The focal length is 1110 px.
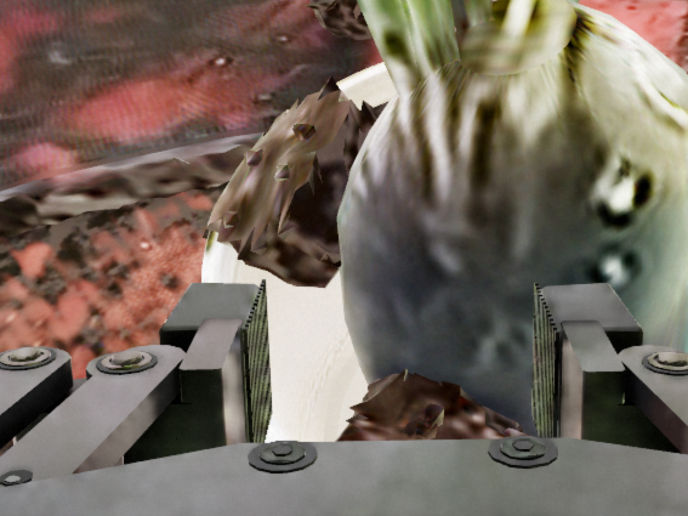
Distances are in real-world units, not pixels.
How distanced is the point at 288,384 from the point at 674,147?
9.6 centimetres

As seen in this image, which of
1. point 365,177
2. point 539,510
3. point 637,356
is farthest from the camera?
point 365,177

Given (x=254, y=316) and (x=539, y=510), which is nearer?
(x=539, y=510)

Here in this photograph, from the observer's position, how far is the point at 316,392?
0.239 metres

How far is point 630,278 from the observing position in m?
0.161

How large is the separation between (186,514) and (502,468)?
2.1 cm

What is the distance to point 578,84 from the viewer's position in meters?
0.149

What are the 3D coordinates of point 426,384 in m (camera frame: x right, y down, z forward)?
(0.013, 0.020, 0.178)

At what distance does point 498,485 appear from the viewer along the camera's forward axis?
0.071 meters

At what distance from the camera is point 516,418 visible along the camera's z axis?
0.183 metres

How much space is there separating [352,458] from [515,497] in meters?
0.012

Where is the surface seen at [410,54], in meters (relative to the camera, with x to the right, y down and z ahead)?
(0.009, -0.029, 0.157)

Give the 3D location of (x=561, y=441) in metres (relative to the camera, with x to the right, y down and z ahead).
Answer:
(0.015, 0.013, 0.077)

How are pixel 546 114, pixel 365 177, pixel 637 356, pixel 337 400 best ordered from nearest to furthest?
pixel 637 356, pixel 546 114, pixel 365 177, pixel 337 400

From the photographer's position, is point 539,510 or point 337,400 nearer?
point 539,510

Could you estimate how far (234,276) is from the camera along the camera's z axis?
0.660 ft

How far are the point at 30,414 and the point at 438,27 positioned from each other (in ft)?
0.260

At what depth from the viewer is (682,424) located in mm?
89

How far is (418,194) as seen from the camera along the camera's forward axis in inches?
6.27

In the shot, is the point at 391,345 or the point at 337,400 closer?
the point at 391,345

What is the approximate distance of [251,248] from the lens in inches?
7.23
